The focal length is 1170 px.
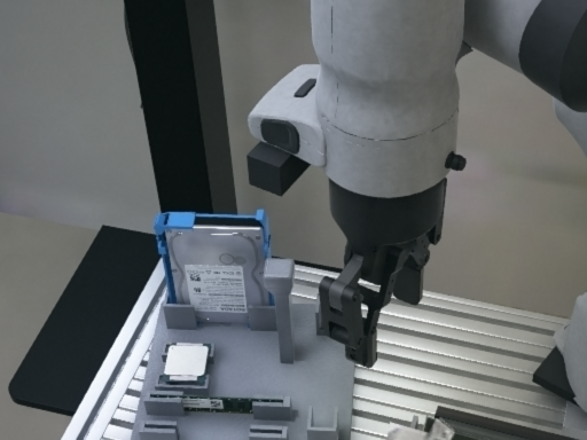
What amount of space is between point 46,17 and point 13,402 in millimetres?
743

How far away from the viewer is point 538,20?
0.645 m

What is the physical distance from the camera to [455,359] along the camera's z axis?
4.110 ft

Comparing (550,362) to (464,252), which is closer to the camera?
(550,362)

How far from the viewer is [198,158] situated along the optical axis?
199.0cm

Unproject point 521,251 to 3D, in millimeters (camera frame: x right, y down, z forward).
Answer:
(441, 61, 2274)

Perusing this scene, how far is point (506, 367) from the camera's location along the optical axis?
4.076 ft

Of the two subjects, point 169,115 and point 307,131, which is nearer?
point 307,131

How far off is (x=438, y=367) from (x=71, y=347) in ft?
4.086

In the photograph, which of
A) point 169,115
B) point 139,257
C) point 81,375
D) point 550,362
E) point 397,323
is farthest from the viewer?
point 139,257

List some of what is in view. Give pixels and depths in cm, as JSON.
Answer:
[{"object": "green ram stick", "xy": [245, 406], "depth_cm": 119.8}, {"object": "processor chip", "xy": [187, 366], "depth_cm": 123.4}, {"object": "blue drive caddy", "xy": [204, 275], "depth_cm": 123.8}]

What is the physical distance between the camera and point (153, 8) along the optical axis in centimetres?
179.4

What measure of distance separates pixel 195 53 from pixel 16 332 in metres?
0.847

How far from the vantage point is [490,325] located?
50.53 inches

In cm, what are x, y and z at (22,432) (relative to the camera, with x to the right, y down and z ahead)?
(-51.4, 40.3, 222.0)

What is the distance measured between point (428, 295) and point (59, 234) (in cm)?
145.1

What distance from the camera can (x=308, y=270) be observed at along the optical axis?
4.451 ft

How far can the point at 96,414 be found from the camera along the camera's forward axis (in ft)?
4.063
